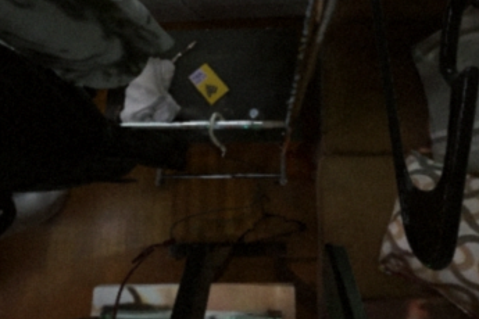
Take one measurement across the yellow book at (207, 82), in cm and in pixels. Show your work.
Physical span ≈ 17.7 cm
Edge pixels: (197, 70), (221, 98)
Span in pixels = √((221 − 197)² + (98 − 70)²) = 37 px
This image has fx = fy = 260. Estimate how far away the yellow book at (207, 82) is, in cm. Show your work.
Depth = focal length × physical span / span in pixels = 260 × 17.7 / 37 = 124.4 cm
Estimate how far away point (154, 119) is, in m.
1.143
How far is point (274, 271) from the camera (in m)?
1.451
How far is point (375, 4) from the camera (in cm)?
19.0
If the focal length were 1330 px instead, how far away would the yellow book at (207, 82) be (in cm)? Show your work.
Depth = focal length × physical span / span in pixels = 1330 × 17.7 / 37 = 636.2 cm
